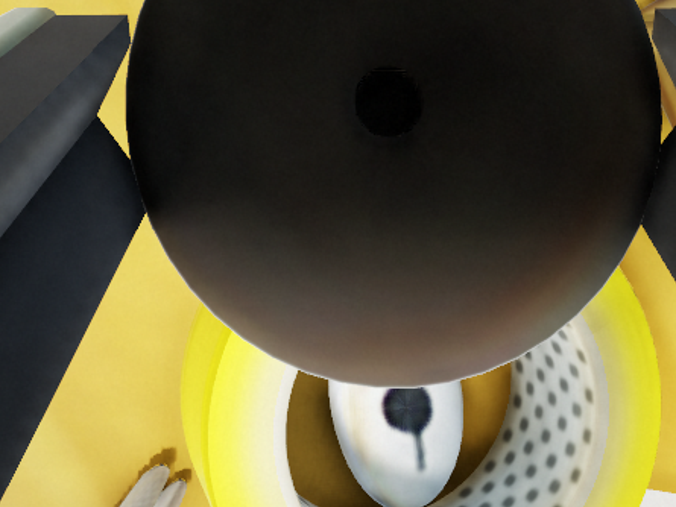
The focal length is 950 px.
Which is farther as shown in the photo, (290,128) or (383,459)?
(383,459)

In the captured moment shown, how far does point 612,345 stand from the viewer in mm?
231

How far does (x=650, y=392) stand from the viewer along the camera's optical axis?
23.5cm

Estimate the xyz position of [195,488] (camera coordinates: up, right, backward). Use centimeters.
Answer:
(-6.2, -3.8, -25.4)

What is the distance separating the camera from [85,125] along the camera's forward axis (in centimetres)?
9.4

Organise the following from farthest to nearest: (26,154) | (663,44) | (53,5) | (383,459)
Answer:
(383,459) → (53,5) → (663,44) → (26,154)

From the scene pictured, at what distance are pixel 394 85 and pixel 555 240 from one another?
2.4 centimetres

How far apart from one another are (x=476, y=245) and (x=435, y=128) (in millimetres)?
13

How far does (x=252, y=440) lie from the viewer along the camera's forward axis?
0.208 metres

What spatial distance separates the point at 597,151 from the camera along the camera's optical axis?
3.76 inches

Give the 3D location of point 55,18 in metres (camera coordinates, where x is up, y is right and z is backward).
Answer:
(0.023, -0.028, -0.093)

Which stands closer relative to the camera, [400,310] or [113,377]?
[400,310]

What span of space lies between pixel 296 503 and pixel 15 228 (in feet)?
0.487

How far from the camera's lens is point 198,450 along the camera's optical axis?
0.713 feet

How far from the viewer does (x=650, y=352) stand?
0.234 m

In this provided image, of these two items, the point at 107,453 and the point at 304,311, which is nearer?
the point at 304,311

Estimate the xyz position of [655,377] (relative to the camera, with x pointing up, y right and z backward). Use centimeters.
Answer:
(-3.0, 7.8, -23.5)

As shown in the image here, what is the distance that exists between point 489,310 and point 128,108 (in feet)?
0.142

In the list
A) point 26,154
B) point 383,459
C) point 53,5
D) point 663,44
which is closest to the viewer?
point 26,154

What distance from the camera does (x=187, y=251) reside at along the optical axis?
98mm

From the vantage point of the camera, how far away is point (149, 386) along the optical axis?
0.248 meters

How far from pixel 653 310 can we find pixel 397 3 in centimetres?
21.5
